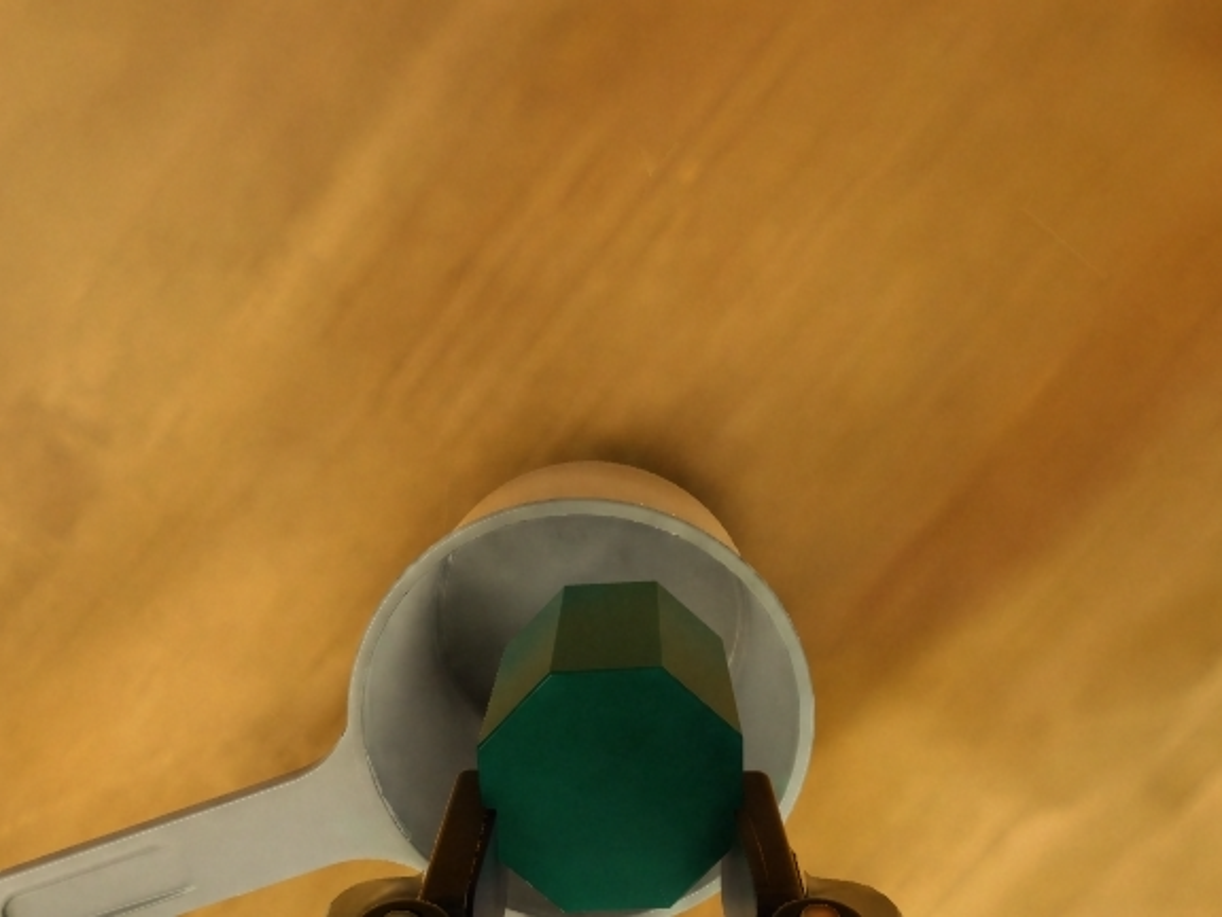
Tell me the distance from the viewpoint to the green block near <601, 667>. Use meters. 0.16 meters
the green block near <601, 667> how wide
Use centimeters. 4 centimeters
